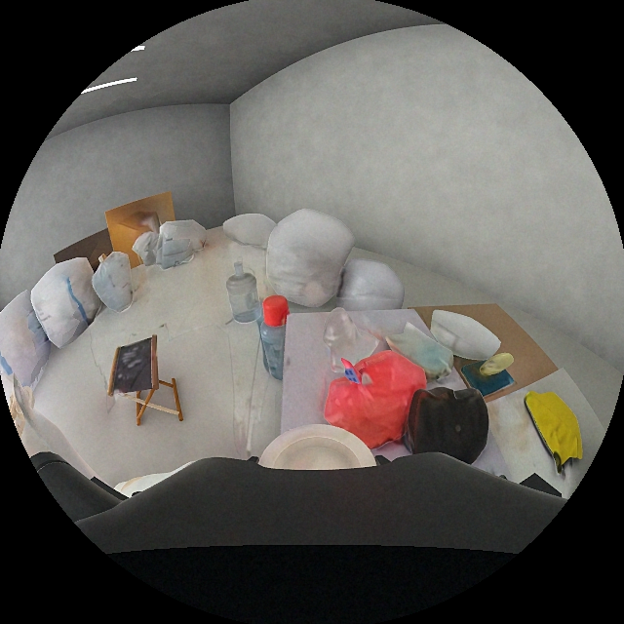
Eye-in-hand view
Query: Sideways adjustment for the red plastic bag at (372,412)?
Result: right by 11.5cm
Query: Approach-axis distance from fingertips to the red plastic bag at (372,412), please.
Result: 26.4cm
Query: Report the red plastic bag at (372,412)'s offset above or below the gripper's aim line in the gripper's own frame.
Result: down by 11.0cm
